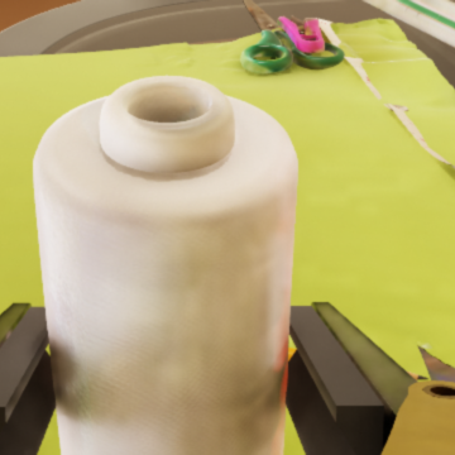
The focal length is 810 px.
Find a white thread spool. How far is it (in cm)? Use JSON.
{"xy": [142, 243], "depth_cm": 13.6}
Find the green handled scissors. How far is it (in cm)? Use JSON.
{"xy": [288, 49], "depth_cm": 53.3}
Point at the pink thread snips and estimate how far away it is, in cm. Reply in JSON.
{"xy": [311, 24], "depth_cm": 55.6}
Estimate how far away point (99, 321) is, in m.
0.15
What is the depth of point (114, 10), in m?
0.64
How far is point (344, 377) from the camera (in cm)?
14.1
